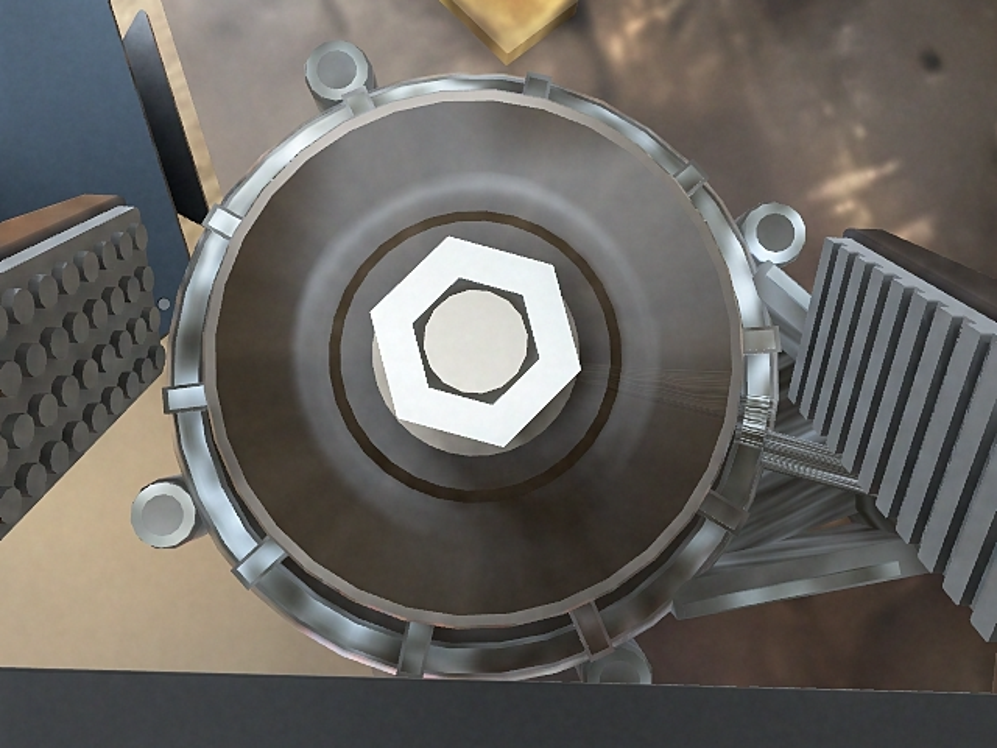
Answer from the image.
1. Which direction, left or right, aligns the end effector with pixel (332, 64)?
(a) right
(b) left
b
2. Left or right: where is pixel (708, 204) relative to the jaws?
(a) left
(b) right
b
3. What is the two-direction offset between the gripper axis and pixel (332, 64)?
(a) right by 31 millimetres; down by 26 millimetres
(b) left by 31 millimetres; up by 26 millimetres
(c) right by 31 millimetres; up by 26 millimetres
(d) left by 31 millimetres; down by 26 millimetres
b
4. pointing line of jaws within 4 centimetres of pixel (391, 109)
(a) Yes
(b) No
a
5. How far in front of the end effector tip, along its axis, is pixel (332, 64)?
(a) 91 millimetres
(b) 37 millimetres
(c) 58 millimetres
c
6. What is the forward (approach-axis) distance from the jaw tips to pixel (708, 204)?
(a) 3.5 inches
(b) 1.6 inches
b
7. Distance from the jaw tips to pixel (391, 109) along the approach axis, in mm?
8 millimetres
